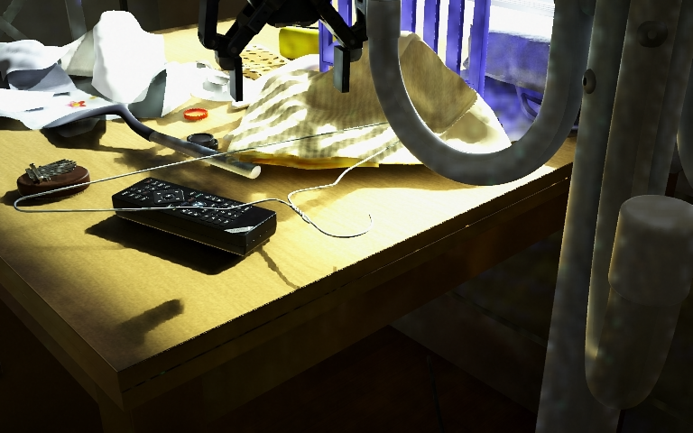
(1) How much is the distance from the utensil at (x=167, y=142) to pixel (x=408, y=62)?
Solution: 30.1cm
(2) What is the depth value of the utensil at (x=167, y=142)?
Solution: 87.0cm
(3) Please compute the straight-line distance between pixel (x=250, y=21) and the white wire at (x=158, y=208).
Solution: 20.6cm
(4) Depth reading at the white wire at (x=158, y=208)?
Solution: 69.6cm
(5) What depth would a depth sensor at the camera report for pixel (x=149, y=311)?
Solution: 59.4cm
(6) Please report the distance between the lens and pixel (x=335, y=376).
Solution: 169.5cm
